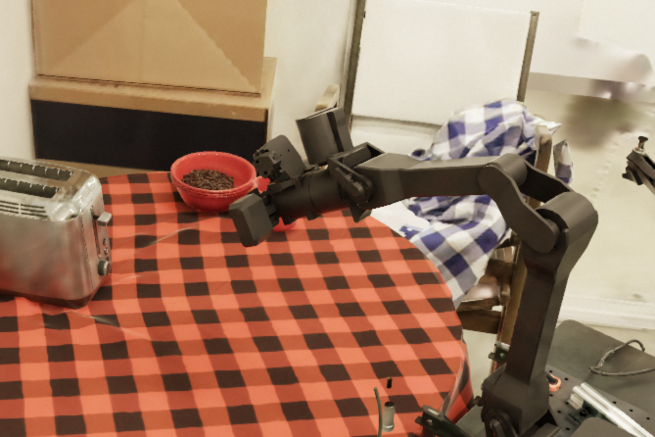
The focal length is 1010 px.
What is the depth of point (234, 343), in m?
1.596
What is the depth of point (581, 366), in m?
1.551
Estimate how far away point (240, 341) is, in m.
1.602
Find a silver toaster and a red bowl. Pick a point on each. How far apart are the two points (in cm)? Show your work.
Silver toaster: at (47, 251), depth ≈ 158.0 cm
Red bowl: at (209, 201), depth ≈ 188.7 cm
Difference across the image ≈ 25.3 cm
Depth difference = 188.7 - 158.0 = 30.7 cm
Total distance = √(difference across the image² + depth difference²) = √(25.3² + 30.7²) = 39.8 cm
